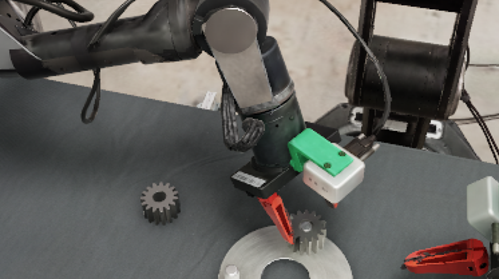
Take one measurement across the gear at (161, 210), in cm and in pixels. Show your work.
Actual size ≈ 4.5 cm
Edges: (157, 185), (164, 225)
Size in the image = √((164 − 157)² + (225 − 185)²) = 41 px
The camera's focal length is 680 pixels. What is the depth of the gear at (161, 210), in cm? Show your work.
Depth = focal length × actual size ÷ size in the image = 680 × 4.5 ÷ 41 = 74.6 cm
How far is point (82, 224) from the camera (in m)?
0.761
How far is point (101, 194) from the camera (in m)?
0.790
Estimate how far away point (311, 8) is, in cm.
249.6
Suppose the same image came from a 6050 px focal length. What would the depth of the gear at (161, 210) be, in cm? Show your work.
Depth = focal length × actual size ÷ size in the image = 6050 × 4.5 ÷ 41 = 664.0 cm
